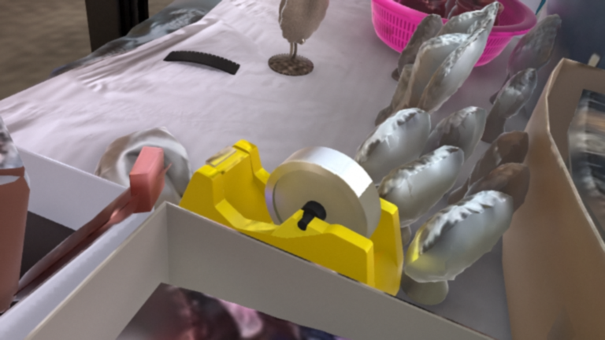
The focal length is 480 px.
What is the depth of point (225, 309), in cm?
28.1
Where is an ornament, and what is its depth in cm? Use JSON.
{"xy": [441, 76], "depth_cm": 51.1}
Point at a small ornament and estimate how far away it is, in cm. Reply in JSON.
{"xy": [454, 238], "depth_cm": 32.0}
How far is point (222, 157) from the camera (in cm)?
37.5
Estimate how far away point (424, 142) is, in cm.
46.8
